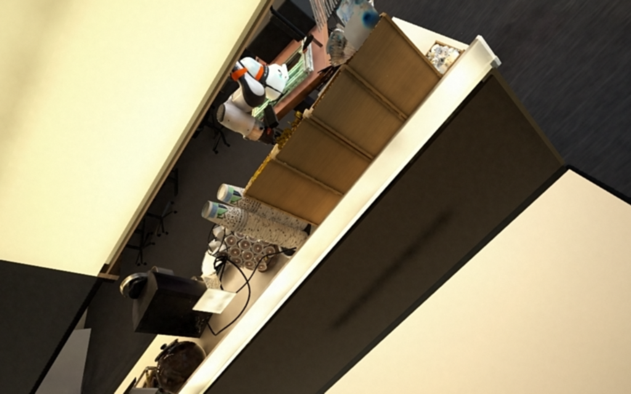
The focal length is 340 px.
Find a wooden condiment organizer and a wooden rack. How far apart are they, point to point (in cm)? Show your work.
Wooden condiment organizer: at (371, 58), depth: about 92.6 cm
Wooden rack: at (354, 122), depth: about 103.2 cm
Difference in the image plane: about 15.7 cm
Depth difference = 103.2 - 92.6 = 10.6 cm
Straight-line distance = sqrt(difference in the image plane^2 + depth difference^2) = sqrt(15.7^2 + 10.6^2) = 18.9 cm
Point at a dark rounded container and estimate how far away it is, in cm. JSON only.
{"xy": [171, 366], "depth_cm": 154.2}
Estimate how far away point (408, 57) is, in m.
0.962
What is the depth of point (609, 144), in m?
1.471
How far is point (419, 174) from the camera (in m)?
1.224
